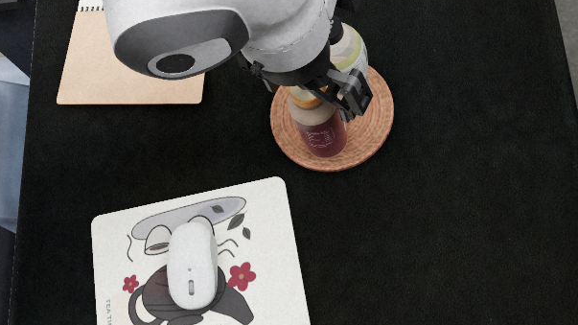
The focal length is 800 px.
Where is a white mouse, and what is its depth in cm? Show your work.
Location: (201, 286)
Edge pixels: (192, 222), (192, 309)
Apparent size = 309 - 222 = 87 px
Physical size ≈ 10.4 cm
Distance from the camera = focal length × physical size / apparent size = 800 × 10.4 / 87 = 95.6 cm
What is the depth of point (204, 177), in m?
1.032
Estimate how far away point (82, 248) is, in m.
1.041
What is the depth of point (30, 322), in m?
1.021
